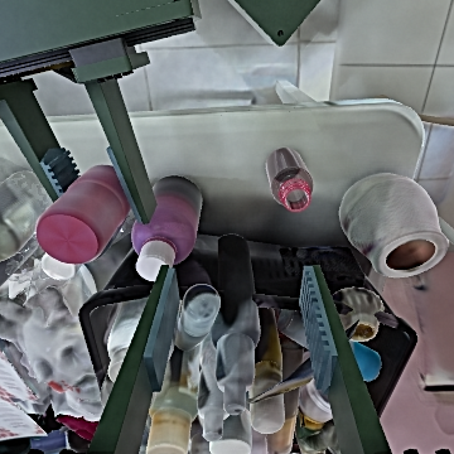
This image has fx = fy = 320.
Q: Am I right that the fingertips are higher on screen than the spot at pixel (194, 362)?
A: Yes.
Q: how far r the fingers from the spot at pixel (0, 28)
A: 146 millimeters, roughly.
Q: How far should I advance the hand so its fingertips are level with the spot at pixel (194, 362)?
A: Around 103 millimeters forward.
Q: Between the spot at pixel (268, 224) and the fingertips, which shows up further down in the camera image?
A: In the camera image, the fingertips appear further down.
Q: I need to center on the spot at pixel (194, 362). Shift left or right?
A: Should be left.
